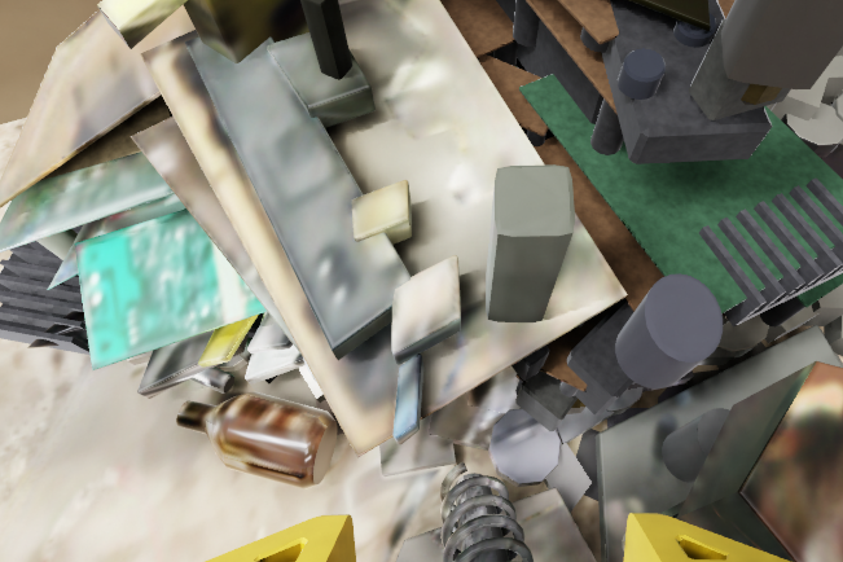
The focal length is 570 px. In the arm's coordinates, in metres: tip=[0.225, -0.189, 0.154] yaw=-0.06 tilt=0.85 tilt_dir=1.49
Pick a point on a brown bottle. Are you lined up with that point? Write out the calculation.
Brown bottle: at (289, 439)
Spot straight below the gripper: (476, 543)
Error right in the picture ≈ -0.069 m
Error up in the picture ≈ 0.034 m
Picture right, in the arm's axes = (cos(yaw), sin(yaw)) = (cos(-0.06), sin(-0.06)) = (0.998, -0.060)
Picture up, in the arm's axes = (-sin(yaw), cos(yaw)) = (0.060, 0.998)
Move = error right × picture right + error up × picture up = -0.069 × (0.998, -0.060) + 0.034 × (0.060, 0.998) = (-0.067, 0.038) m
Target = tip + move = (0.225, -0.189) + (-0.067, 0.038) = (0.158, -0.151) m
Length of the move = √((-0.067)² + 0.038²) = 0.077 m
Lined up (within 0.02 m)? 0.077 ≥ 0.02, so no
